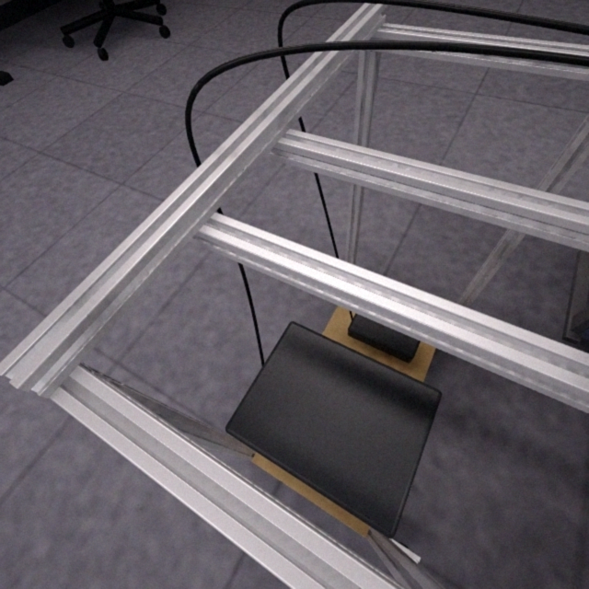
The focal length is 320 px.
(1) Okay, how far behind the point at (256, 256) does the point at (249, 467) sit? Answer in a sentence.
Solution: The distance from the camera to the point at (249, 467) minus the distance to the point at (256, 256) comes out to 45.6 cm.
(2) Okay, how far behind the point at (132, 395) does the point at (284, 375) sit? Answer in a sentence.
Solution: The distance from the camera to the point at (284, 375) minus the distance to the point at (132, 395) comes out to 17.3 cm.
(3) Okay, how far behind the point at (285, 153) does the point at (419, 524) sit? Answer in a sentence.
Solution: The distance from the camera to the point at (419, 524) minus the distance to the point at (285, 153) comes out to 31.3 cm.
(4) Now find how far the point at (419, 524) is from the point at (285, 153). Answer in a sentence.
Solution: Taking depth into account, the point at (285, 153) and the point at (419, 524) are 66.9 cm apart.
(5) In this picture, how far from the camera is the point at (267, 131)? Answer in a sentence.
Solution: Relative to the camera, the point at (267, 131) sits at a depth of 23.8 cm.
